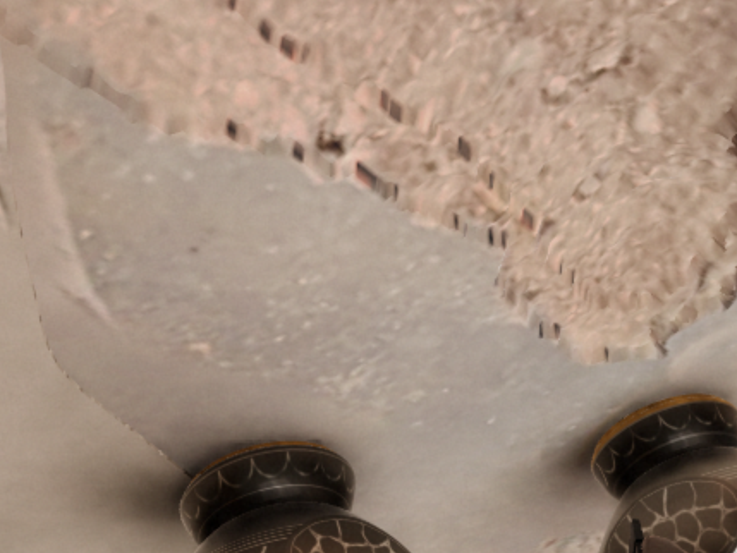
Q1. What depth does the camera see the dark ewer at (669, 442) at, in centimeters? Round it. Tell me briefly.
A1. The dark ewer at (669, 442) sits 50 cm from the camera.

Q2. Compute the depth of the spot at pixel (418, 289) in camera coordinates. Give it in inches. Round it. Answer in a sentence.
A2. From the viewpoint of this photo, the spot at pixel (418, 289) is 16 in away.

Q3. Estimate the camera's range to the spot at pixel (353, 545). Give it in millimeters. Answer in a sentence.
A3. The camera sees the spot at pixel (353, 545) at a depth of 434 mm.

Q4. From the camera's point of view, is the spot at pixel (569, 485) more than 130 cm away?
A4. No.

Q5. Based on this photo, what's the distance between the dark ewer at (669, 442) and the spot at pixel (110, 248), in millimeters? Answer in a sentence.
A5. A straight line from the dark ewer at (669, 442) to the spot at pixel (110, 248) would be 270 mm long.

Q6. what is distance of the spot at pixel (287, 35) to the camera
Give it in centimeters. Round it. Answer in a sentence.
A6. The range from the camera to the spot at pixel (287, 35) is 33 cm.

